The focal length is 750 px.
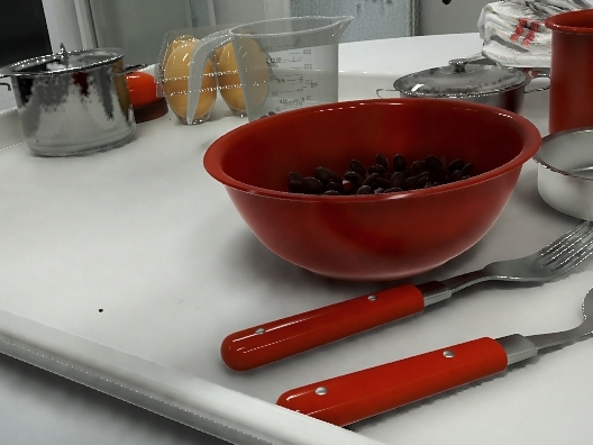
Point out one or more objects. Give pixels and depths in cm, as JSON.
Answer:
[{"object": "clear plastic measuring cup", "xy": [270, 67], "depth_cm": 53.2}, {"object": "fork", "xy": [302, 337], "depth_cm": 29.3}, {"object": "tall steel pot", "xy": [60, 118], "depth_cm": 58.0}]

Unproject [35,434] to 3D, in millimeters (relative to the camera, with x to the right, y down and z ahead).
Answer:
(-96, 78, 278)

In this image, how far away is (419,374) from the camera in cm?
25.9

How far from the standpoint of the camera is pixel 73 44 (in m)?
1.753

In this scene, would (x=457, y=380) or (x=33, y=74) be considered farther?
(x=33, y=74)

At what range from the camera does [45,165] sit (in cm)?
58.0

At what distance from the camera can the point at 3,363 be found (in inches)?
12.85

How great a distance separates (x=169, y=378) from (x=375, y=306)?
0.096 meters

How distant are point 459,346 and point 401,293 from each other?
0.149ft

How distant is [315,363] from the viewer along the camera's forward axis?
0.293m

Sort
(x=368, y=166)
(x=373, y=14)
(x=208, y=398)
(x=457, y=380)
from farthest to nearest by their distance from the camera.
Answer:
(x=373, y=14)
(x=368, y=166)
(x=457, y=380)
(x=208, y=398)

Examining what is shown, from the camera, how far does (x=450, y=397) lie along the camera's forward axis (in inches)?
10.41

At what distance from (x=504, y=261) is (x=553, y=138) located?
124 mm

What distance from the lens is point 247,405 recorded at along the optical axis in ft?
0.755

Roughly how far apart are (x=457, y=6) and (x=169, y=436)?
1.140 m

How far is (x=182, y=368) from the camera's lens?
0.299 metres

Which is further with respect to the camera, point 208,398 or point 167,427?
point 167,427

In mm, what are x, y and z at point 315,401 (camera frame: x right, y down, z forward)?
(6, 59, 248)
